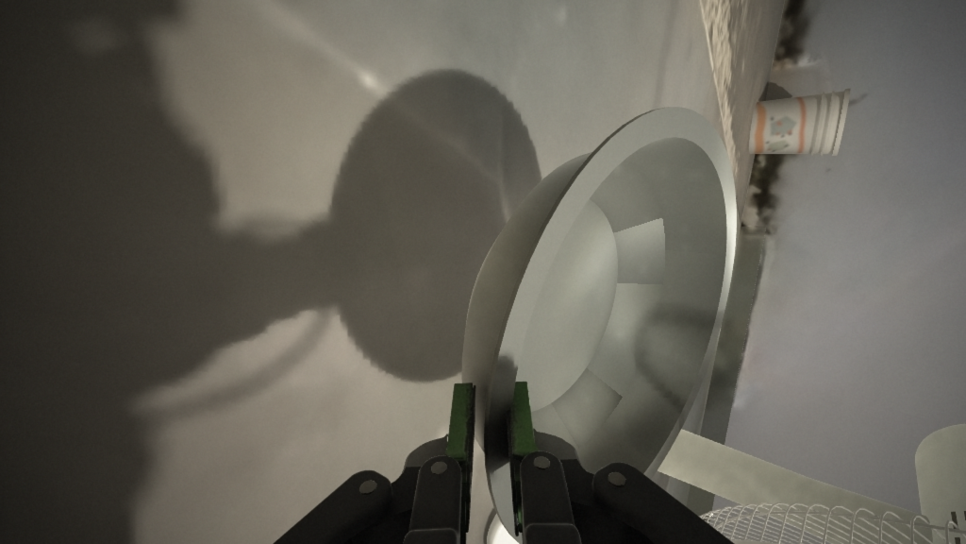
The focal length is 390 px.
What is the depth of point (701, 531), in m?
0.087
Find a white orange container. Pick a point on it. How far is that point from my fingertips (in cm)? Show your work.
Where the fingertips would meet: pixel (490, 408), depth ≈ 15.5 cm
White orange container: pixel (802, 134), depth ≈ 145.3 cm
Ahead = object depth − fingertip depth = 145.3 − 15.5 = 129.8 cm
Right of the fingertips ≈ 117.3 cm
Down from the fingertips ≈ -55.9 cm
Total distance = √(ahead² + right² + down²) = √(129.8² + 117.3² + (-55.9)²) = 183.7 cm
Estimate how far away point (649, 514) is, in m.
0.092
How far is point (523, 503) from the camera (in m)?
0.099
